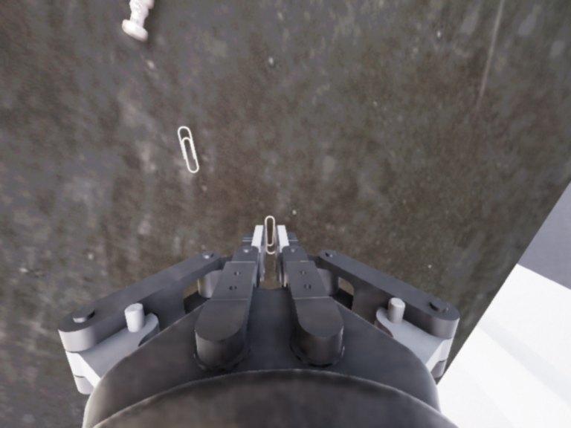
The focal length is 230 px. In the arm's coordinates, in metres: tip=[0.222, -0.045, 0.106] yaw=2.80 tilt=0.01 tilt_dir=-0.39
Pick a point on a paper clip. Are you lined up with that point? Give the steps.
Paper clip: pixel (184, 146)
Spot straight below the gripper: (270, 234)
Error right in the picture: about -0.056 m
Error up in the picture: about 0.061 m
Picture right, in the arm's axes = (cos(yaw), sin(yaw)) = (cos(2.80), sin(2.80)) = (-0.942, 0.335)
Picture up, in the arm's axes = (-sin(yaw), cos(yaw)) = (-0.335, -0.942)
Move = error right * picture right + error up * picture up = -0.056 * (-0.942, 0.335) + 0.061 * (-0.335, -0.942) = (0.032, -0.076) m
Goal = tip + move = (0.222, -0.045) + (0.032, -0.076) = (0.254, -0.121) m
Length of the move = sqrt(0.032^2 + (-0.076)^2) = 0.082 m
Lined up (within 0.02 m)? 0.082 >= 0.02, so no
